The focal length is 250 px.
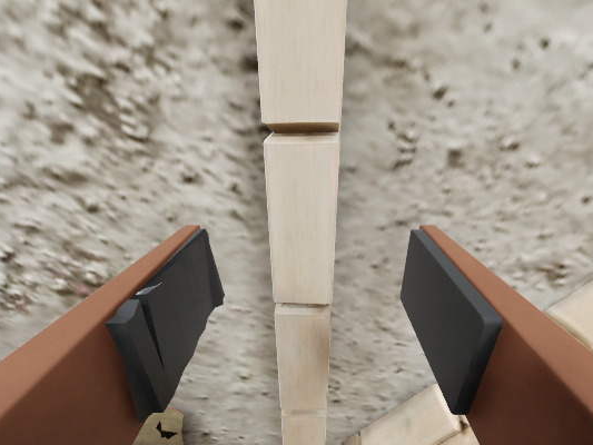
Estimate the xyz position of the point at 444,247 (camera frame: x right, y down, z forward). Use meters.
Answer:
(0.036, 0.006, 0.058)

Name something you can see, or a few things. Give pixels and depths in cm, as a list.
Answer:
- pale wooden grooved rod (294, 157): 8.5 cm

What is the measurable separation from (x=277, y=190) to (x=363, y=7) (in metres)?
0.071

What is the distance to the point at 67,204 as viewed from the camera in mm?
127

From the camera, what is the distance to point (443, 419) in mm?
142

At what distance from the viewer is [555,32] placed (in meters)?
0.085

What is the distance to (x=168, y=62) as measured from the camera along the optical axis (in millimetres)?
100

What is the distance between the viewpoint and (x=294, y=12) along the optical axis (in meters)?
0.069

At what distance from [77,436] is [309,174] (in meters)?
0.076

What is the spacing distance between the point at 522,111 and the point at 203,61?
0.127 meters

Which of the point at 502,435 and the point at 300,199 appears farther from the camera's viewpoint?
the point at 300,199

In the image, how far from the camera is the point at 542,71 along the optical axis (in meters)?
0.090

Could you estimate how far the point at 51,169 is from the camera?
0.396ft

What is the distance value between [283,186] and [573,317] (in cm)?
16.3

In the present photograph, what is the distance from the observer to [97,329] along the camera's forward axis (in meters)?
0.042

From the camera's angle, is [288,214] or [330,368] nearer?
[288,214]

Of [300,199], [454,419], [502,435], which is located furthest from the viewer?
[454,419]

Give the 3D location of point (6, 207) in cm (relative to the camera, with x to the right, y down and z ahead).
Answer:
(-13.3, -0.7, 13.0)
